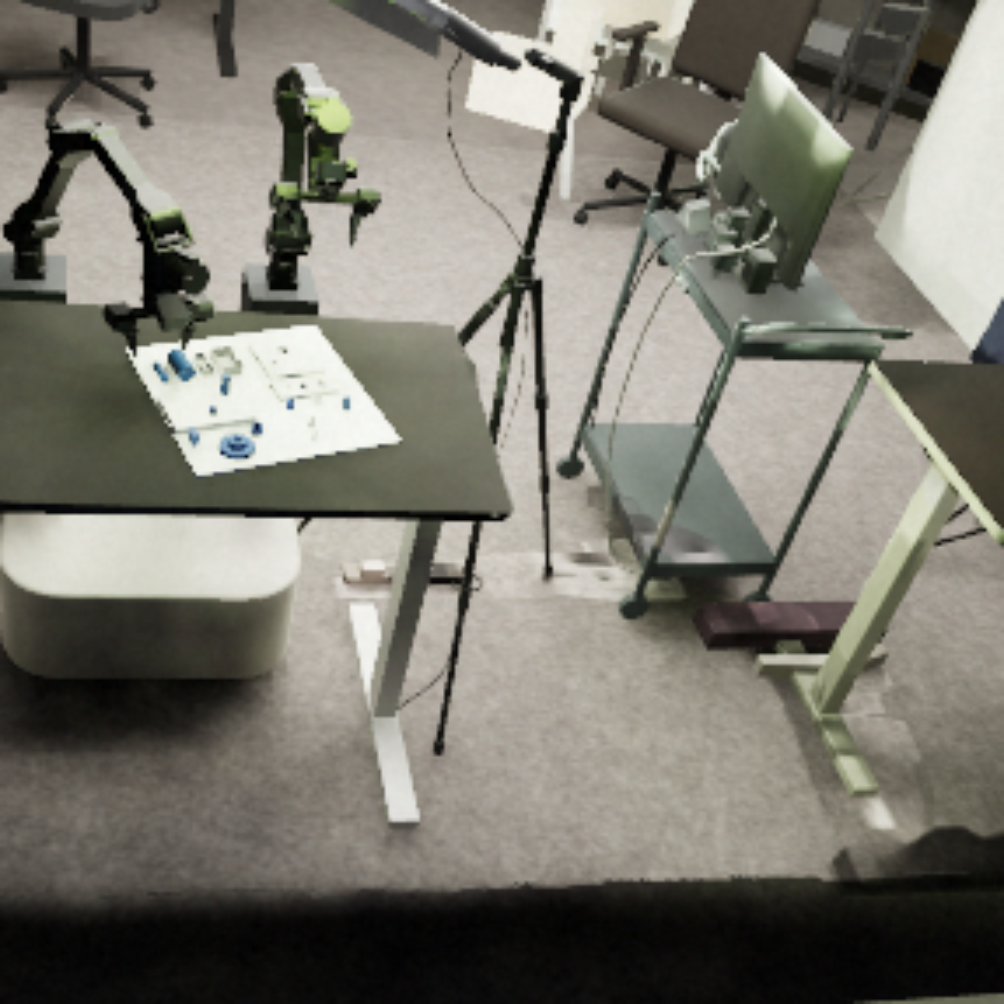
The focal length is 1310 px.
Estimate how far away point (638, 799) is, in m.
2.912
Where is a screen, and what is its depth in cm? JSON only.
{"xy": [781, 176], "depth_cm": 293.1}
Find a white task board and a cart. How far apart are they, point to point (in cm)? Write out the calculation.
White task board: pixel (309, 365), depth ≈ 244.0 cm
Cart: pixel (701, 519), depth ≈ 340.7 cm
Difference in the image plane ≈ 100.9 cm
Depth difference = 340.7 - 244.0 = 96.7 cm
Distance = √(difference in the image plane² + depth difference²) = √(100.9² + 96.7²) = 139.8 cm
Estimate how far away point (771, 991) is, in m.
2.590
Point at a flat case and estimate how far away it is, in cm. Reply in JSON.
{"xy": [746, 620], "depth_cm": 332.9}
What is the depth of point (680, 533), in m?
3.348
